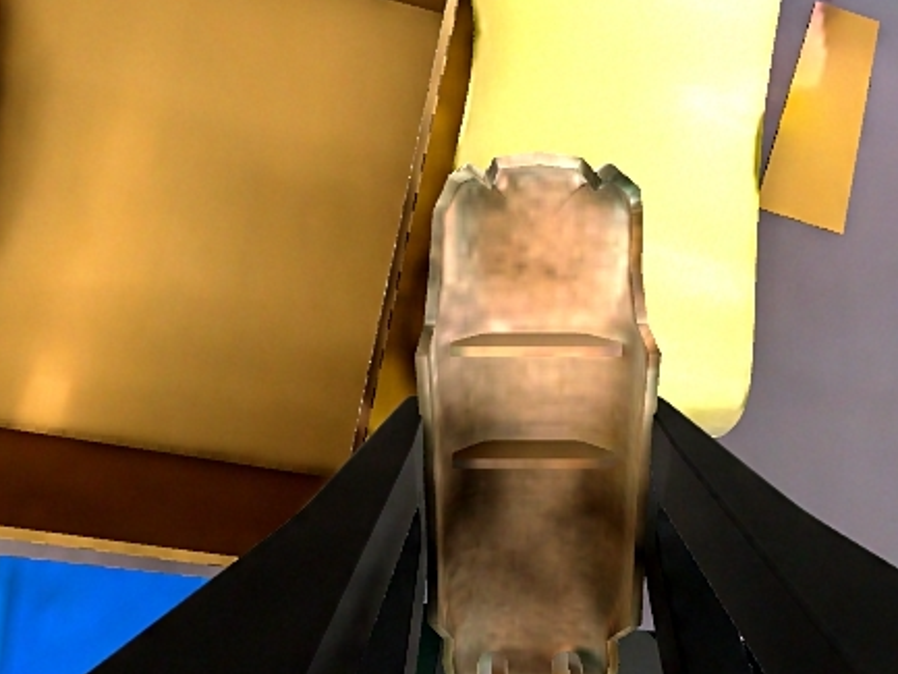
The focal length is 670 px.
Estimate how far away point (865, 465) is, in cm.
24.7
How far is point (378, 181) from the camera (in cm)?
22.0
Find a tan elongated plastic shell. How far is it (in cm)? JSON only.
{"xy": [542, 596], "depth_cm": 10.5}
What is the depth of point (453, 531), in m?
0.098
